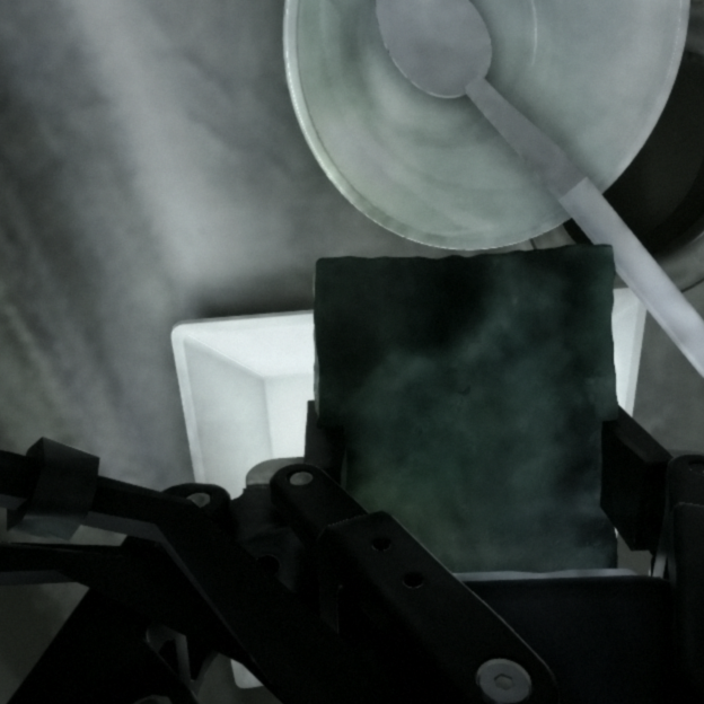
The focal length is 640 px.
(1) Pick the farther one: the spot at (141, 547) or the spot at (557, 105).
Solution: The spot at (557, 105).
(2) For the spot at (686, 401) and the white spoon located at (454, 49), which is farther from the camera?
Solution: The spot at (686, 401).
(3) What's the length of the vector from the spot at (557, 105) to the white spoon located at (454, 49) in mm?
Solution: About 42 mm.
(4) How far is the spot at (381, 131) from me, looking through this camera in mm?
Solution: About 224 mm.
